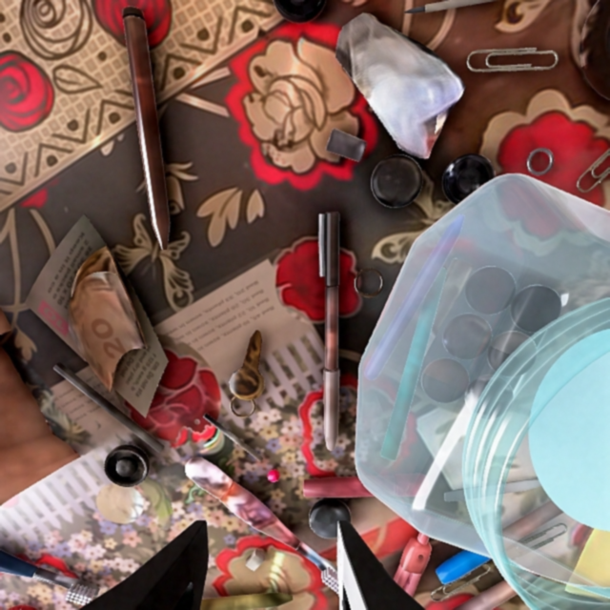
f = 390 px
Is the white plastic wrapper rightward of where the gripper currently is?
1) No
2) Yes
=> 2) Yes
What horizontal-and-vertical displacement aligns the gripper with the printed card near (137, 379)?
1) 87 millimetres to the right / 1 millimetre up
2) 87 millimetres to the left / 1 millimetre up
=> 2) 87 millimetres to the left / 1 millimetre up
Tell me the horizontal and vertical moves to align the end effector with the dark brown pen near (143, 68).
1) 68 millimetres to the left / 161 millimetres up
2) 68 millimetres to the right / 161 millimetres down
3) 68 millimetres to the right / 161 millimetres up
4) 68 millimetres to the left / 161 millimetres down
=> 1) 68 millimetres to the left / 161 millimetres up
